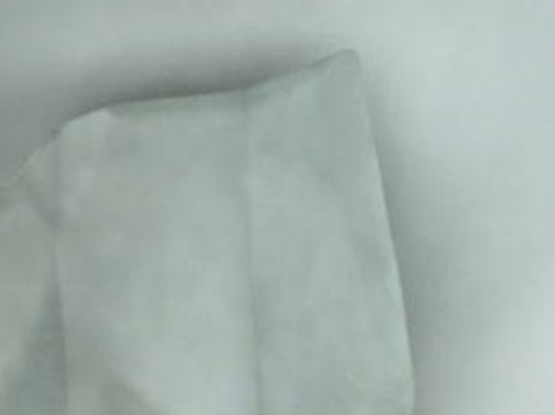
Question: Which is at a greater distance from the camera, pixel (74, 31) or pixel (298, 414)?
(A) pixel (74, 31)
(B) pixel (298, 414)
Answer: A

Question: So how far away from us is pixel (75, 262) in this picture?
(A) 0.128 m
(B) 0.208 m
Answer: B

Question: Tell me how far into the scene pixel (541, 321) sits, measured from the camera.
(A) 0.365 m
(B) 0.205 m
Answer: B

Question: Please determine how far apart pixel (541, 321) and pixel (543, 105) are.
(A) 0.022 m
(B) 0.034 m
(C) 0.050 m
(D) 0.015 m
Answer: C

Question: Pixel (316, 40) is less than 0.3 m from camera, true?
(A) Yes
(B) No
Answer: A

Question: How much distance lies between pixel (74, 31) and pixel (113, 127), point to point?
(A) 0.045 m
(B) 0.026 m
(C) 0.014 m
(D) 0.080 m
Answer: B

Question: Checking: how far is pixel (543, 105) from my camera right now?
(A) 0.316 m
(B) 0.205 m
Answer: B

Question: What is the depth value of pixel (113, 127)?
(A) 0.051 m
(B) 0.102 m
(C) 0.025 m
(D) 0.204 m
Answer: D

